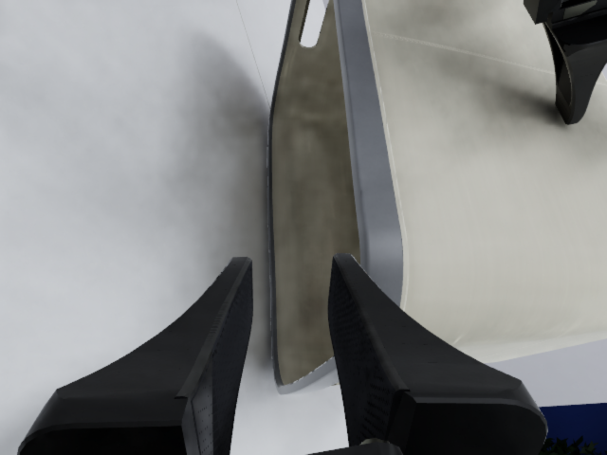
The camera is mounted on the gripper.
The left/right displacement of pixel [10, 422] relative to the tool tip is 12.1 cm left.
Looking through the wrist camera, the vertical separation between the gripper's forward line and pixel [34, 412] is 8.2 cm down.
To line up with pixel [239, 446], the gripper must shift left.
To line up with pixel [34, 412], the gripper must shift left.
The forward distance from the fingertips along the gripper's pointing direction to pixel [34, 412] is 1.6 cm.
The axial distance from the jaws to pixel [10, 422] is 0.8 cm.
Projected onto the approach axis, the distance from the fingertips to pixel [239, 446] comes to 8.4 cm.
